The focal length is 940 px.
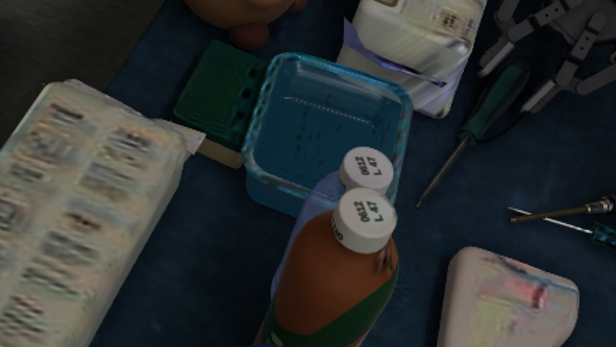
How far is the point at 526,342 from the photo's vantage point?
0.67 meters

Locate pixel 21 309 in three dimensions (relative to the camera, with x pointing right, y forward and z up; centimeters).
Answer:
(-17.0, 54.7, -8.1)

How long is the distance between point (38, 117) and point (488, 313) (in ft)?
1.13

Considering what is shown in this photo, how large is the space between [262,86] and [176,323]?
0.20m

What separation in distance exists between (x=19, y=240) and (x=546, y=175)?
45.6 centimetres

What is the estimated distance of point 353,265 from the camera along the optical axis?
0.49 m

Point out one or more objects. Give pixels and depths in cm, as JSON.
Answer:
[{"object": "large screwdriver", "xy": [519, 74], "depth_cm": 85.0}]

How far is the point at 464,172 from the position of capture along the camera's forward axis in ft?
2.61

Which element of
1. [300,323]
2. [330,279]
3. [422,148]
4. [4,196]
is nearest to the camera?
[330,279]

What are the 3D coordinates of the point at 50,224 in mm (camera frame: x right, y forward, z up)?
(-164, 586, -33)

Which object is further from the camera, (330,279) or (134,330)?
(134,330)

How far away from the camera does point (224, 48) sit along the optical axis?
2.528 feet

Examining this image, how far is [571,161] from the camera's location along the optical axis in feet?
2.75

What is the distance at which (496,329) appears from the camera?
67.1 centimetres

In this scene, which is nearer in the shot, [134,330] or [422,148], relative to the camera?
[134,330]

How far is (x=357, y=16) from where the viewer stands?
771mm

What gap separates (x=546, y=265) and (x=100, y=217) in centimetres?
36.1

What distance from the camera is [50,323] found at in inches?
21.51
